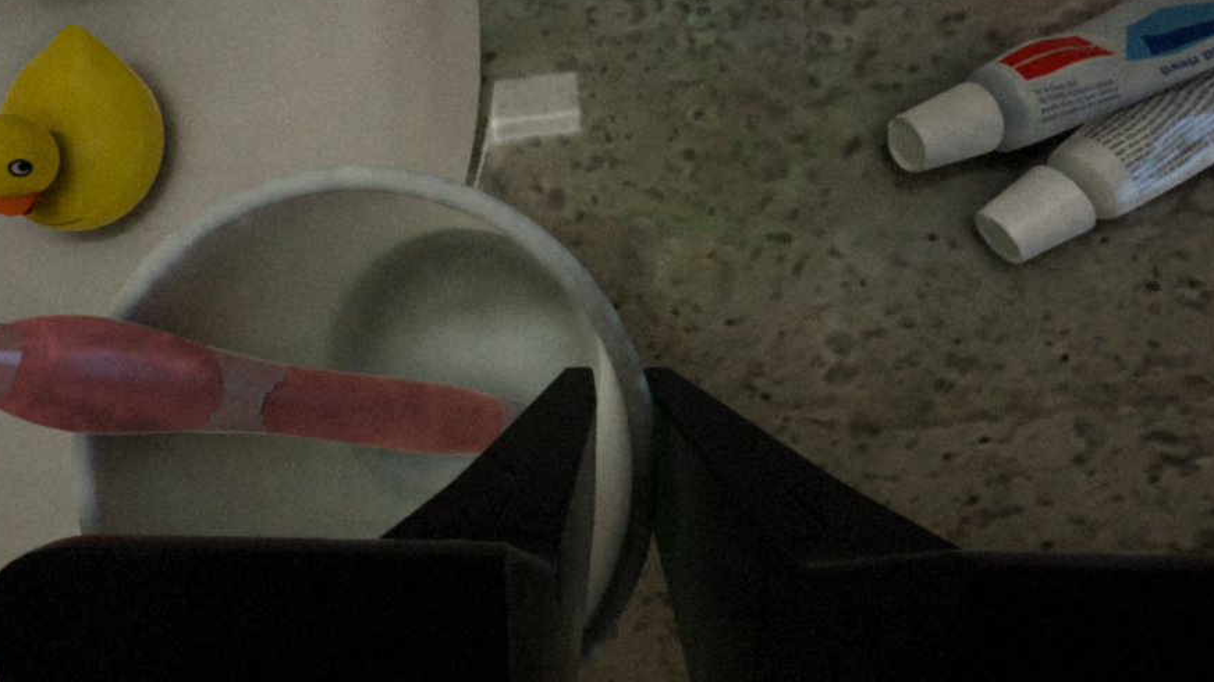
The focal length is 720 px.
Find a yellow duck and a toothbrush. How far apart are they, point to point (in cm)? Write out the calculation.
Yellow duck: pixel (88, 113), depth ≈ 31.2 cm
Toothbrush: pixel (31, 373), depth ≈ 7.7 cm
Difference across the image ≈ 16.0 cm
Depth difference = 31.2 − 7.7 = 23.5 cm
Total distance = √(difference across the image² + depth difference²) = √(16.0² + 23.5²) = 28.4 cm
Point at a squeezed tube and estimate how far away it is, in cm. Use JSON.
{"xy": [1197, 21], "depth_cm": 17.7}
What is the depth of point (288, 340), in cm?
14.4
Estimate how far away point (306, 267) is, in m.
0.132
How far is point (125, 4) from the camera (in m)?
0.357
